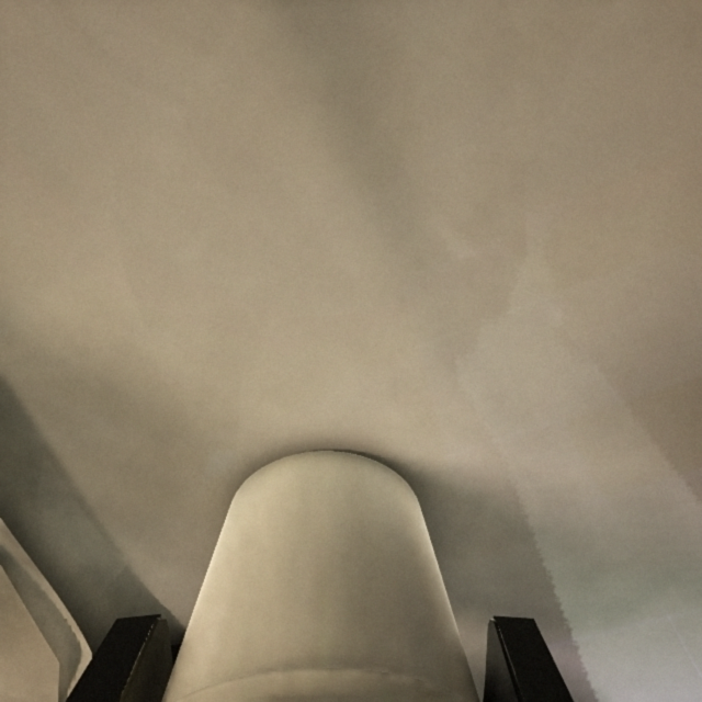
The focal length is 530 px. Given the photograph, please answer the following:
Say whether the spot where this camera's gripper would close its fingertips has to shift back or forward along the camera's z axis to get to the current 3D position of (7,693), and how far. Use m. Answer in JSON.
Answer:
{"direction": "forward", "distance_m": 0.030}

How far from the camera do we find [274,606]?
6.5 centimetres

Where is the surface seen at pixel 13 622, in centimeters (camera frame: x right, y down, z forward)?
(-6.4, 5.1, 10.0)

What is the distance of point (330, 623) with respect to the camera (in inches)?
2.44

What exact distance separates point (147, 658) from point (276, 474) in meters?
0.031

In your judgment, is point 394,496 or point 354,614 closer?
point 354,614

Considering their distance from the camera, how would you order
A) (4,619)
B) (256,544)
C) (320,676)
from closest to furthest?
(320,676) < (256,544) < (4,619)

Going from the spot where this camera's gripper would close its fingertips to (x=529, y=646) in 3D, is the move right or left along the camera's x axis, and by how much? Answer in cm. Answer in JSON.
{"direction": "right", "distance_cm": 2.8}

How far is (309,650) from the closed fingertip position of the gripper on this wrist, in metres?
0.028

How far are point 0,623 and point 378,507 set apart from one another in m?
0.079

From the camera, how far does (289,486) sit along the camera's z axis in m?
0.084

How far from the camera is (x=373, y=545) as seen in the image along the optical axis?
0.243 feet

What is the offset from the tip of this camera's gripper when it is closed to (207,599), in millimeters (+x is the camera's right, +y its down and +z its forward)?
(-16, -13, -10)

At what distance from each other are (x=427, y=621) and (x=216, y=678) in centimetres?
2.6

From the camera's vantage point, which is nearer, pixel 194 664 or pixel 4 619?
pixel 194 664

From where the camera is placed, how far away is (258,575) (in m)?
0.070

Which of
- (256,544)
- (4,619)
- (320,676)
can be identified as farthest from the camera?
(4,619)

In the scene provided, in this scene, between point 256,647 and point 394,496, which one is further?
point 394,496

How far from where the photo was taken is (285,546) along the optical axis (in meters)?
0.073

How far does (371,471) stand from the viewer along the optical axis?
0.089 metres

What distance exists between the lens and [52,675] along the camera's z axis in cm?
10.5

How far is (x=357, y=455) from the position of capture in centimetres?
9.2

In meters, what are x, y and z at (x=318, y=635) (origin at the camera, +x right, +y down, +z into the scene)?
(-0.004, 0.033, 0.060)

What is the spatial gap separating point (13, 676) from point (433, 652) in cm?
9.5

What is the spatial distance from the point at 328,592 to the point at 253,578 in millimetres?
11

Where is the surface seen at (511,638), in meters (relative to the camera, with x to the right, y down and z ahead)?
(0.022, 0.040, 0.072)
